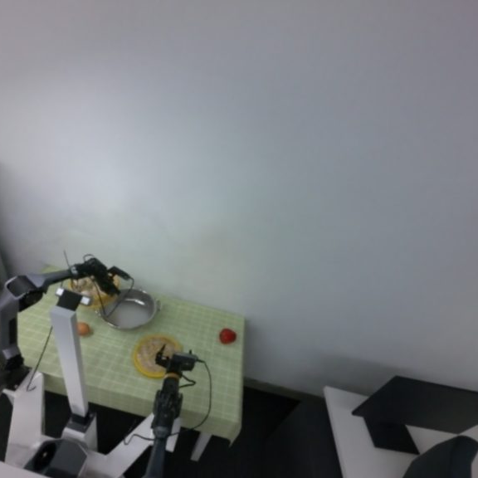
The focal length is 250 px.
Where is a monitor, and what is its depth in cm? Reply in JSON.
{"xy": [396, 398], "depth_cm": 95.6}
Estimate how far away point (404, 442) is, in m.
1.11
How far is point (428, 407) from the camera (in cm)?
97.5
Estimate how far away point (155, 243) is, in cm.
132.7
